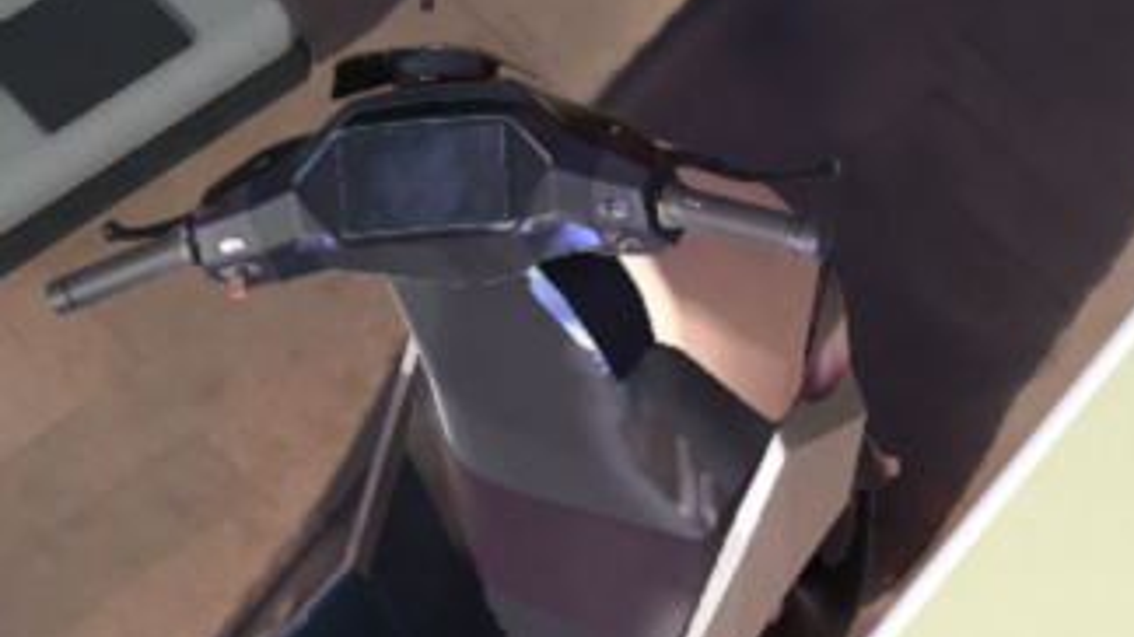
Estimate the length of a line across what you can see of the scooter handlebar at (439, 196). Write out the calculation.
Real span ≈ 17.7 cm
Opposite edges: (431, 84), (446, 283)
Span in the image = sqrt((446 - 431)^2 + (283 - 84)^2) = 200 px
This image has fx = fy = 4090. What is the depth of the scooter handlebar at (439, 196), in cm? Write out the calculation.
Distance = focal length * real span / span in the image = 4090 * 17.7 / 200 = 362.0 cm
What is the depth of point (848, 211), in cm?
476.3
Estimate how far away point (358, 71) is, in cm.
353.0
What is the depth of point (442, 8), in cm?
483.9
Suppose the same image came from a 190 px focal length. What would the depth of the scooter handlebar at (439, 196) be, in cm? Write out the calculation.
Distance = focal length * real span / span in the image = 190 * 17.7 / 200 = 16.8 cm
